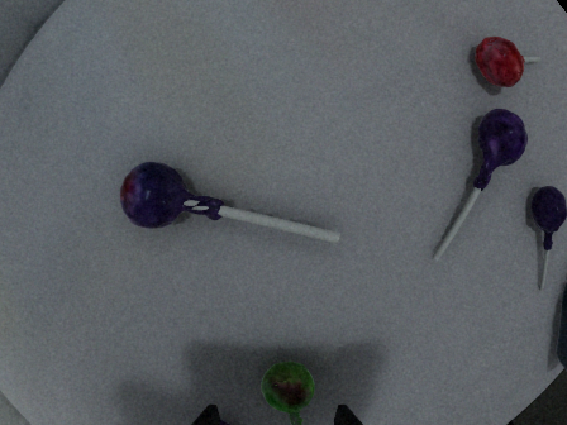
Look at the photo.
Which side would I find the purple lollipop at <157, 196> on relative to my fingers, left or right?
Left
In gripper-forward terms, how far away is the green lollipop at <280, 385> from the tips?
Approximately 1.4 centimetres
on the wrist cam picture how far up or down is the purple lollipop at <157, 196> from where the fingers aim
8.9 centimetres up
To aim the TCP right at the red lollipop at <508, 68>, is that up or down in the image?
Up
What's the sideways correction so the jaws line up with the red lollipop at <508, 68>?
10.5 centimetres right
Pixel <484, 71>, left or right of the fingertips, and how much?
10.0 centimetres right
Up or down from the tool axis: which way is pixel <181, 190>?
Up
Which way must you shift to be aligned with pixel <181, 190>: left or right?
Left
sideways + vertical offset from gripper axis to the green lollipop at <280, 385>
0.1 centimetres right; 0.5 centimetres up
